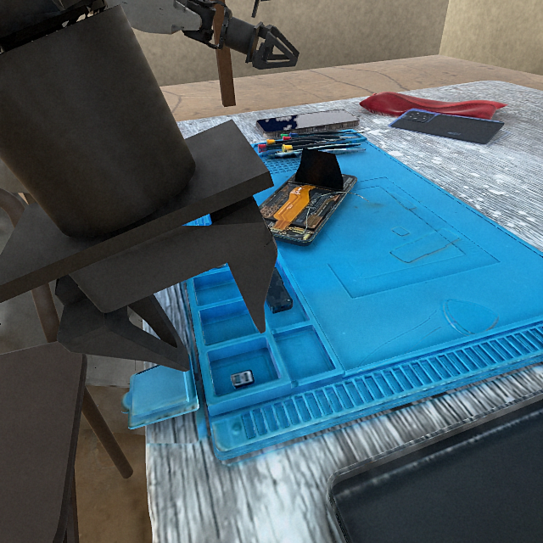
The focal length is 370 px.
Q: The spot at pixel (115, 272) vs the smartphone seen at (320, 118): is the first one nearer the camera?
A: Yep.
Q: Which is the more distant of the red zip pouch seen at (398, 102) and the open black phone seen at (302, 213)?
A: The red zip pouch, by depth.
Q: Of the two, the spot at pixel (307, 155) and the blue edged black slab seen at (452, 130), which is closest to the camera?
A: It looks like the spot at pixel (307, 155) is nearer.
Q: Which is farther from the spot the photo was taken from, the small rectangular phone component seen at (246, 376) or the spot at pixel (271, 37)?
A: The spot at pixel (271, 37) is the more distant one.
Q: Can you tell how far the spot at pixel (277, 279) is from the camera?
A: The camera is 30.8 cm from the spot at pixel (277, 279).
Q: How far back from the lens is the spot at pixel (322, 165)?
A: Its depth is about 41.1 cm.
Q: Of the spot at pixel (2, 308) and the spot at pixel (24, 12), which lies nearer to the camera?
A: I'd say the spot at pixel (24, 12).
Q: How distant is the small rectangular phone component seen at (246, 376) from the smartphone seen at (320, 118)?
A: I'd say 54.9 cm.
